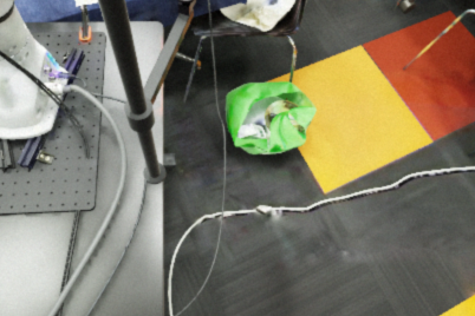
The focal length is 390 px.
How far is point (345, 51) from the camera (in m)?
2.04
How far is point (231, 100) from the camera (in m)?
1.61
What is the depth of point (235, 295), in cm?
152.9
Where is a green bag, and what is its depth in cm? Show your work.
Pixel: (280, 122)
Endpoints: (225, 117), (312, 117)
Size in the image = 312 - 225 = 87 px
True size ≈ 35.4 cm
Distance = focal length × true size / size in the image = 390 × 35.4 / 87 = 158.7 cm
